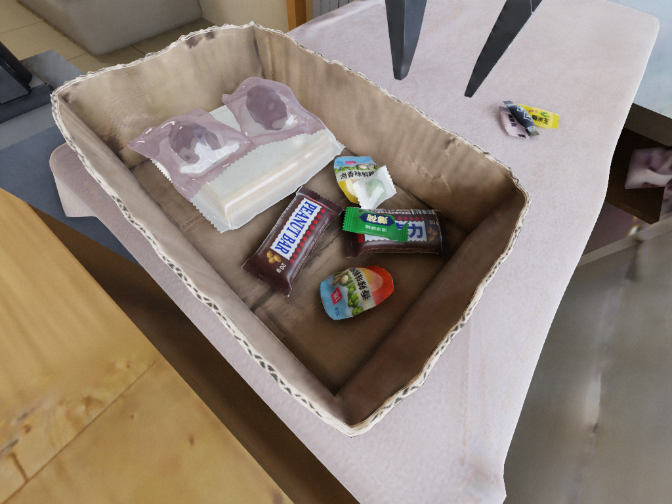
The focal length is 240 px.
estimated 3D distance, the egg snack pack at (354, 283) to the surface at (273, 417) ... 21.7 inches
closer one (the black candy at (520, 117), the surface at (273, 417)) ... the black candy at (520, 117)
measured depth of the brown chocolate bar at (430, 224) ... 6.8 inches
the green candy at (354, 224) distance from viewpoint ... 6.6 inches
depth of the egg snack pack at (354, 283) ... 5.8 inches
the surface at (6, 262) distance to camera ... 16.7 inches
